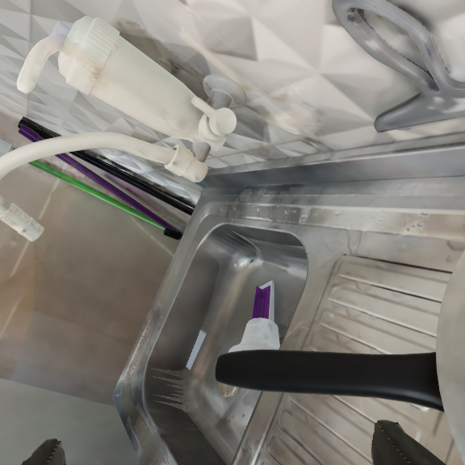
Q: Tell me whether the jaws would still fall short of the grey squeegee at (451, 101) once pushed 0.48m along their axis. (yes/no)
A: No.
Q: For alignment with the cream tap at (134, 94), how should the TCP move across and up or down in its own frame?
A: 0.060m to the left, 0.077m up.
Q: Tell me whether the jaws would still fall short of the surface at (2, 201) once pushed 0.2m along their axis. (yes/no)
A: Yes.
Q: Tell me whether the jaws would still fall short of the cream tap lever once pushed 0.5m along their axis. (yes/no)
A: No.
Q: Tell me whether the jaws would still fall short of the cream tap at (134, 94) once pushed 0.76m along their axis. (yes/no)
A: No.
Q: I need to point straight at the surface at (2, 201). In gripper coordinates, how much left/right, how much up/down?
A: 0.219m to the left, 0.036m down.
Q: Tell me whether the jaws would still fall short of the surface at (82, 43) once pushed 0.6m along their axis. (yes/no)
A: No.
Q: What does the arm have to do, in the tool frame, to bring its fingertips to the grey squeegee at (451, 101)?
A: 0.191m to the right, 0.075m up, 0.220m forward.
